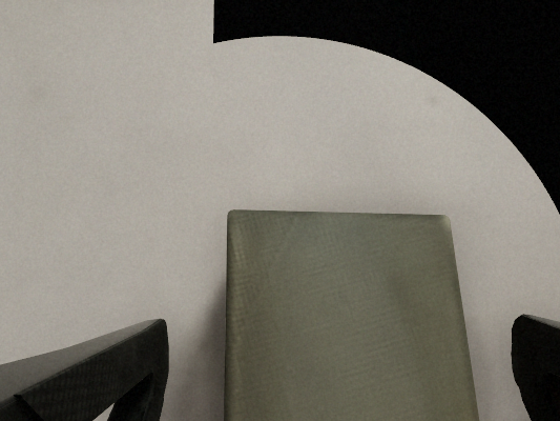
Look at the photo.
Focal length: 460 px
The range from the camera to the spot at [286, 321] is 0.10 metres.
The camera sees the spot at [457, 308] at a depth of 0.10 metres.
The real-world distance between the spot at [266, 348] and the spot at [129, 340] is approximately 0.03 metres.
Along the camera's viewing axis, the spot at [129, 340] is 0.08 metres out.
Between the spot at [7, 380] and the spot at [266, 348], the one more in the foreground is the spot at [7, 380].
